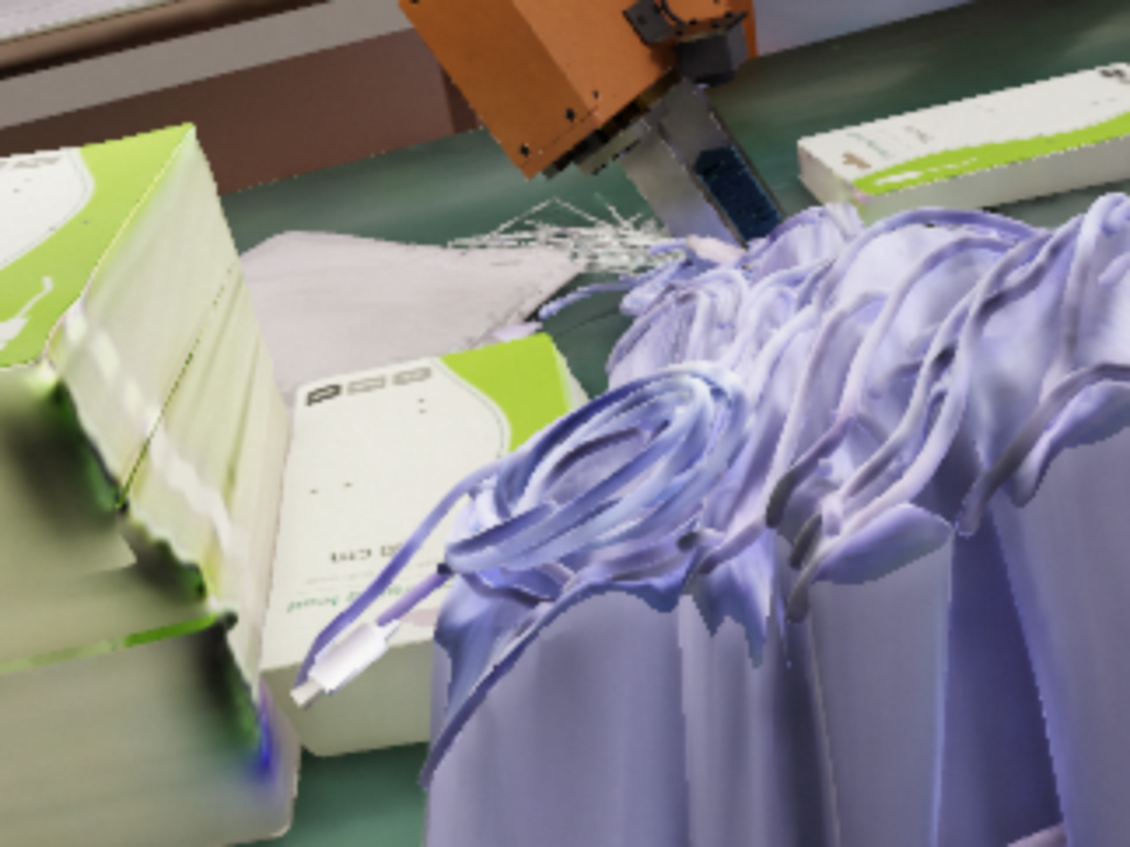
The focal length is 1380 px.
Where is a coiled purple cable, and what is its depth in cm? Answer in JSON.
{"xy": [666, 484], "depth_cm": 30.5}
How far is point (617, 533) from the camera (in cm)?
31.2
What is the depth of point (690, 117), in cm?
62.3
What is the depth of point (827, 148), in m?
0.71
